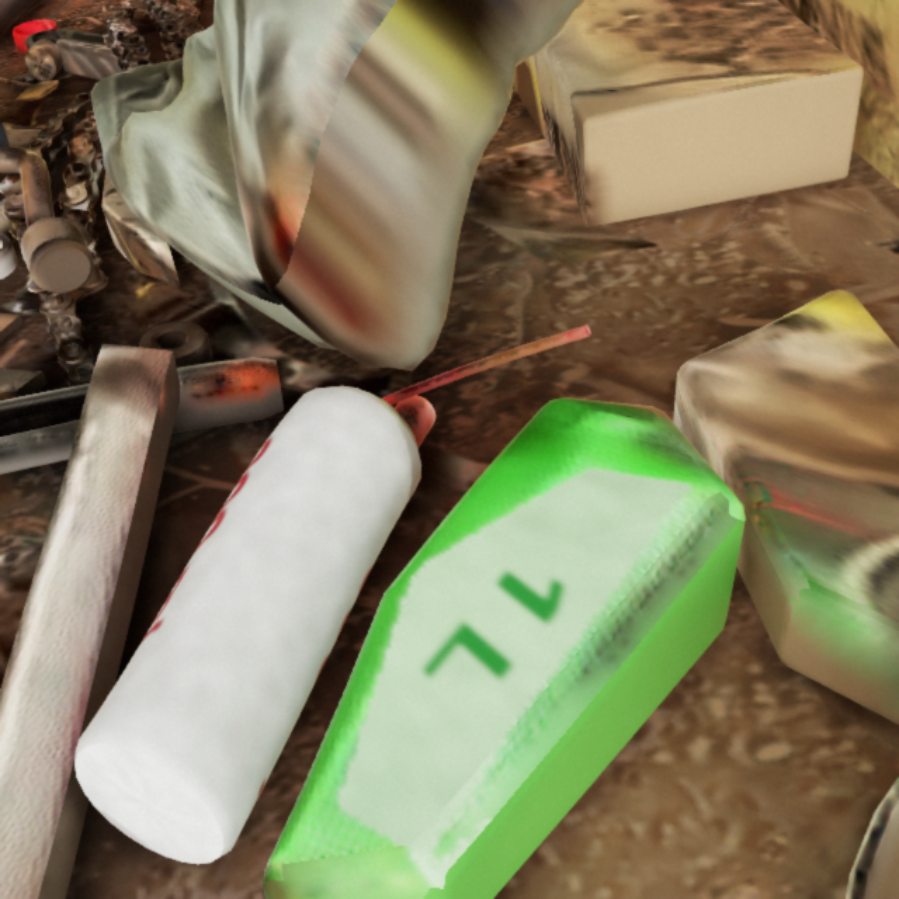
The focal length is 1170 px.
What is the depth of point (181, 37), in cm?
75.8
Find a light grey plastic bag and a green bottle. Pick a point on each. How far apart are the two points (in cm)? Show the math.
Light grey plastic bag: at (263, 152), depth: about 45.6 cm
Green bottle: at (412, 766), depth: about 29.5 cm
Offset in the image plane: about 20.6 cm
Depth offset = 45.6 - 29.5 = 16.1 cm
Total distance = sqrt(offset in the image plane^2 + depth offset^2) = sqrt(20.6^2 + 16.1^2) = 26.1 cm
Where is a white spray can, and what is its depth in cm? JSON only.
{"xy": [276, 620], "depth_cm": 33.8}
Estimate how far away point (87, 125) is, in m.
0.616
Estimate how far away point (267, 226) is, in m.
0.456
